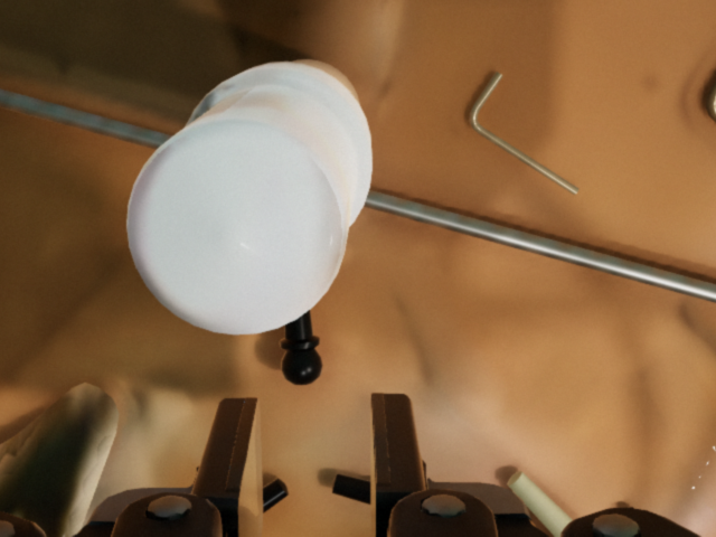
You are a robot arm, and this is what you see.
How much distance separates the camera from the black bridge pin seen at (293, 366)? -> 18.5 cm
Find the distance between the spot at (602, 263) and the camera. -> 18.2 cm
what is distance between the spot at (342, 149) and the black bridge pin seen at (293, 366) -> 9.0 cm
The spot at (305, 121) from the small slim bottle seen at (229, 243), distance? -> 1.7 cm
The small slim bottle seen at (229, 243) and the spot at (41, 483): which is further from the camera? -> the spot at (41, 483)
